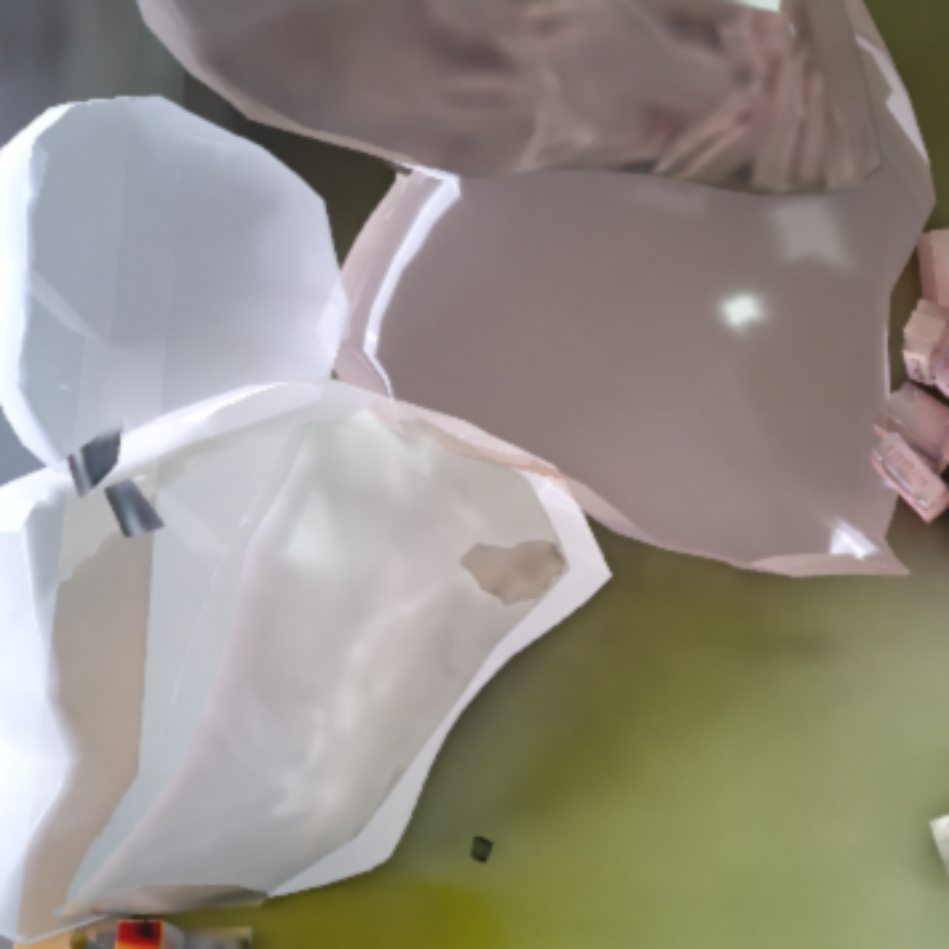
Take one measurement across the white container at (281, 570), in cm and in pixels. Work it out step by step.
Real size ≈ 27.2 cm
Endpoints: (268, 152), (292, 892)
Size in pixels = √((292 - 268)² + (892 - 152)²) = 740 px
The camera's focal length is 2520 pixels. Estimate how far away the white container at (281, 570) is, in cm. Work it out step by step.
Depth = focal length × real size / size in pixels = 2520 × 27.2 / 740 = 92.6 cm
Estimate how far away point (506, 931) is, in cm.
92.3
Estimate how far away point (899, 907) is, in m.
0.899
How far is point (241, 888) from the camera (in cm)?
94.0
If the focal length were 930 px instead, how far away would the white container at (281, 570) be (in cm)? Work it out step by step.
Depth = focal length × real size / size in pixels = 930 × 27.2 / 740 = 34.2 cm
